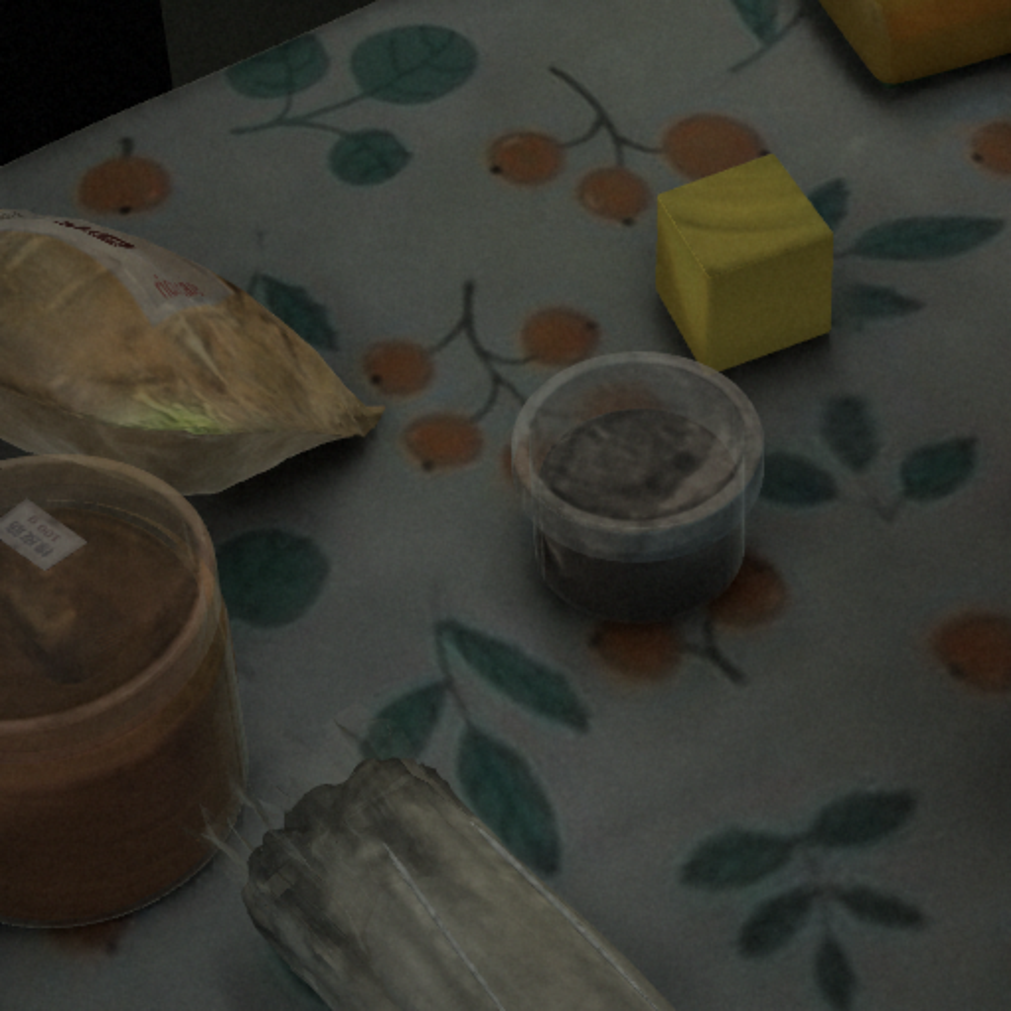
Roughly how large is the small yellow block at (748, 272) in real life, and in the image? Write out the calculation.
Actual size: about 4.7 cm
Endpoints: (713, 174), (776, 351)
Size in pixels = sqrt((776 - 713)^2 + (351 - 174)^2) = 188 px
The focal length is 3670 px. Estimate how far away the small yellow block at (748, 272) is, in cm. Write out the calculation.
Depth = focal length * actual size / size in pixels = 3670 * 4.7 / 188 = 91.8 cm
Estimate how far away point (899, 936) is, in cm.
79.9
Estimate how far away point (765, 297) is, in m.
0.905
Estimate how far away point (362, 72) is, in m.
1.000
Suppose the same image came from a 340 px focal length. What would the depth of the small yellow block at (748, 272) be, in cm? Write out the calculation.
Depth = focal length * actual size / size in pixels = 340 * 4.7 / 188 = 8.5 cm
